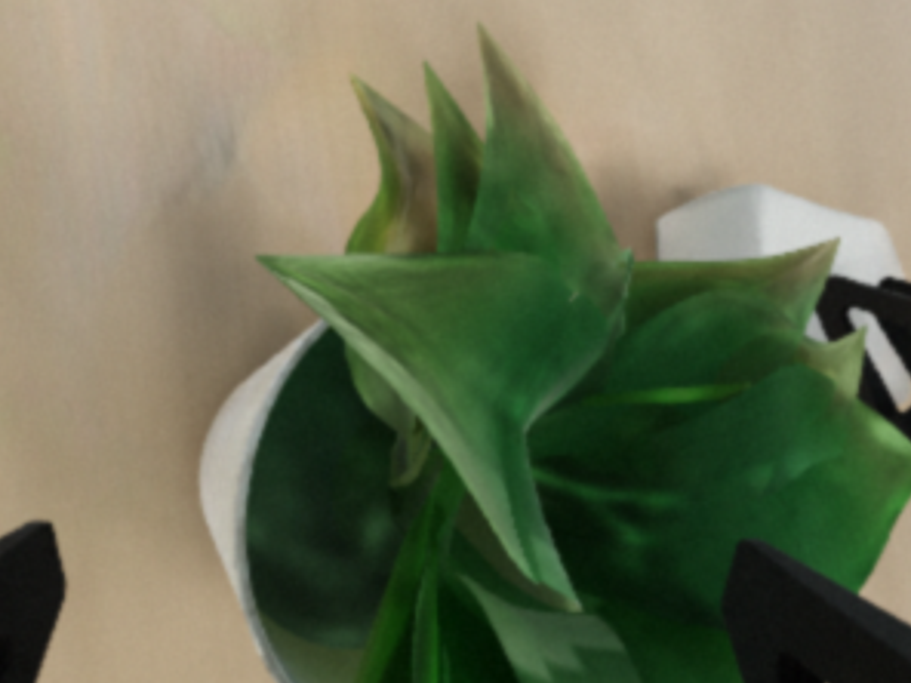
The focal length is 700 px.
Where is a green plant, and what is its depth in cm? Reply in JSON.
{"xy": [450, 650], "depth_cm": 12.3}
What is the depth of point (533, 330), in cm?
12.5
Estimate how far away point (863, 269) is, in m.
0.33
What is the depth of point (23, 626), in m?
0.09
